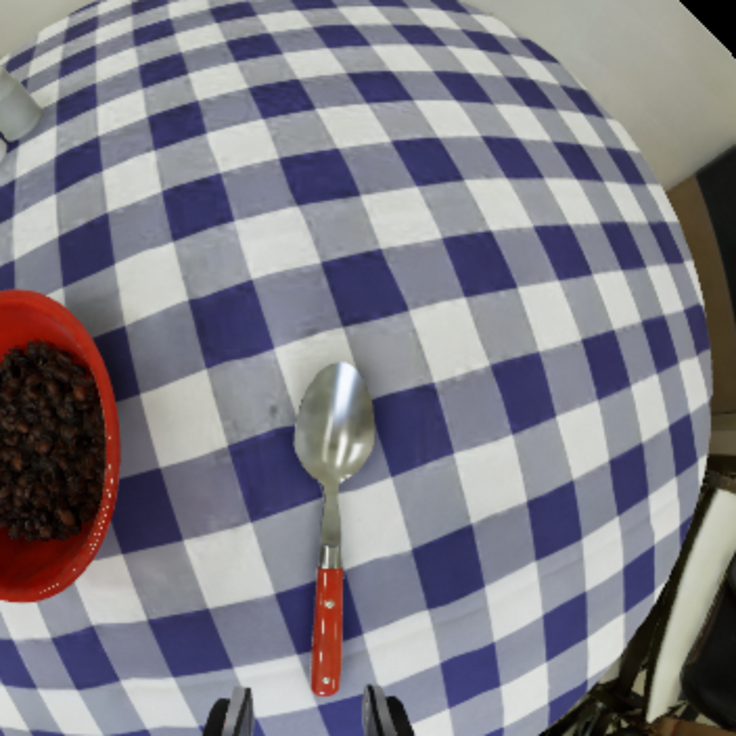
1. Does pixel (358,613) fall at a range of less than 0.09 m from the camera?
no
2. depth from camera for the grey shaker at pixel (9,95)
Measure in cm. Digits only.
16.6
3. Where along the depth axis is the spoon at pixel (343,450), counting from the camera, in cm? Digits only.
20.6
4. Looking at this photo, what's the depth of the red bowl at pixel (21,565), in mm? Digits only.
131
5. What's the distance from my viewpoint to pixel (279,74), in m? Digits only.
0.256
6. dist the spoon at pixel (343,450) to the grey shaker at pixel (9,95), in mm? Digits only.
384
